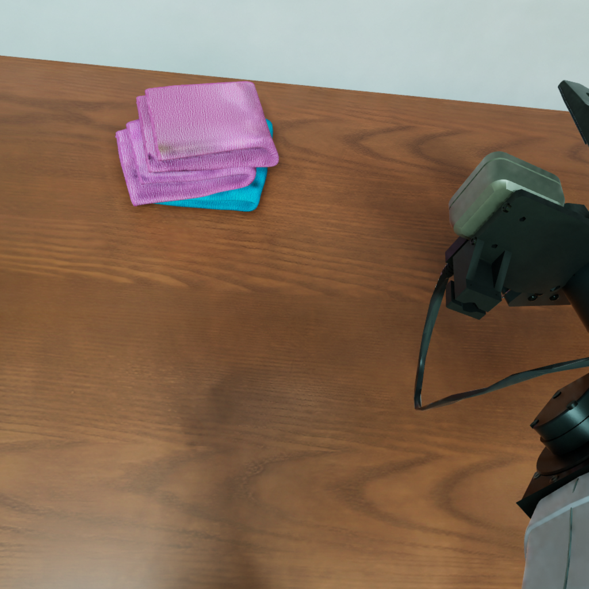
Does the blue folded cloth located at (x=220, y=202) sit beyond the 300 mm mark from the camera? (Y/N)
Y
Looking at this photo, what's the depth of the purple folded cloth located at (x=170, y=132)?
I'd say 587 mm.
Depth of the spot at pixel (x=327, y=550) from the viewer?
Its depth is about 488 mm.
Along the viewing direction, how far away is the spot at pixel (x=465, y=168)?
I'd estimate 721 mm.
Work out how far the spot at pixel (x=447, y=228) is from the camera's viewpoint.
It's 672 mm away.
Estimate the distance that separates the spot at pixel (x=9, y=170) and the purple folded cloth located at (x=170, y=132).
Approximately 225 mm.
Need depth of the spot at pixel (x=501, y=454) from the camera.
Close to 547 mm.
